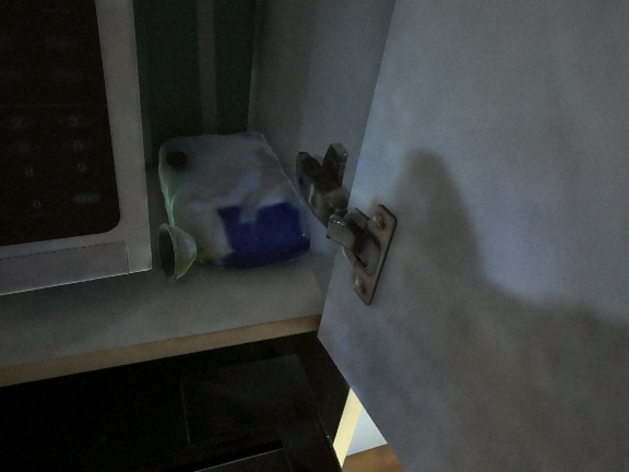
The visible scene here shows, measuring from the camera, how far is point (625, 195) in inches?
5.33

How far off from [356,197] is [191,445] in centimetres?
19.5

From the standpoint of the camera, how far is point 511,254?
175 millimetres

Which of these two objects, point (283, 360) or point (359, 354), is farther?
point (283, 360)

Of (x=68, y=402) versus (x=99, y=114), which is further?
(x=68, y=402)

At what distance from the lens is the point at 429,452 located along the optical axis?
0.794 ft

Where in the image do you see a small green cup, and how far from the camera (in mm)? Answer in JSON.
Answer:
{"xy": [179, 261], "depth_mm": 321}

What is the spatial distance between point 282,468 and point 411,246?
7.29 inches

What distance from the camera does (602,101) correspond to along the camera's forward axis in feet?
0.447

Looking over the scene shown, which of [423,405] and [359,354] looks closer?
[423,405]

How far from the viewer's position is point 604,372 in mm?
150

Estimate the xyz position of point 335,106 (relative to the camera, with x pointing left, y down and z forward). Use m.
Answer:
(-0.014, -0.082, 0.298)

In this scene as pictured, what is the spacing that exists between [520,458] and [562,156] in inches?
4.82

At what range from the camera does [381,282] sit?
0.830 feet

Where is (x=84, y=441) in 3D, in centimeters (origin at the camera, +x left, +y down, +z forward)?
(14.9, 13.4, 31.2)

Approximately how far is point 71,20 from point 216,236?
170 millimetres

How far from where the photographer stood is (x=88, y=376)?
349 mm

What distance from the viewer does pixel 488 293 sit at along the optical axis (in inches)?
7.40
